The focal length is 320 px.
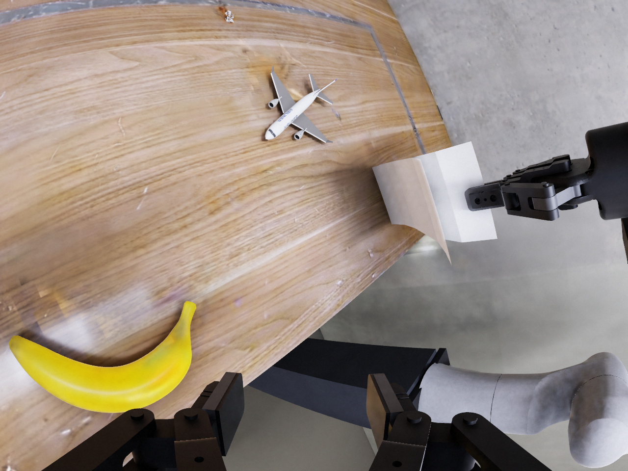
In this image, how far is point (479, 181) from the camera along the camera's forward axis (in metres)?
0.272

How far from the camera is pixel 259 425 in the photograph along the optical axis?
1.216 metres

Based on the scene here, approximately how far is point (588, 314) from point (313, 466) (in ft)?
4.712

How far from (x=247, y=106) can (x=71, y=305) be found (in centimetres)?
29.5

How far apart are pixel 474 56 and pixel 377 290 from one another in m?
0.884

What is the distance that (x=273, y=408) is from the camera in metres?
1.280

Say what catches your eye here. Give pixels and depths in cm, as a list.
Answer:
- yellow banana (157, 369): 22.3 cm

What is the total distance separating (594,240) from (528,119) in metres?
0.377

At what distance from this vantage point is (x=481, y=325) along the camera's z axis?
3.138 ft

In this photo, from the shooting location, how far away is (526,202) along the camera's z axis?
0.667ft

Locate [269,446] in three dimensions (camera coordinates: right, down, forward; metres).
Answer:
(-0.202, 0.961, 1.224)

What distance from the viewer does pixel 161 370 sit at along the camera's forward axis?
224 mm

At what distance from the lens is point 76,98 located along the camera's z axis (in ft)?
0.743

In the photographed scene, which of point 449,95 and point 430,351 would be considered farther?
point 449,95

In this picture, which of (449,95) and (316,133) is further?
(449,95)

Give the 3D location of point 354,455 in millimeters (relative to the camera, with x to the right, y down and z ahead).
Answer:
(242, 1295, 1566)

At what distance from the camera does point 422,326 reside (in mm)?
1124

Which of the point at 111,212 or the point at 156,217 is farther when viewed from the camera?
the point at 156,217
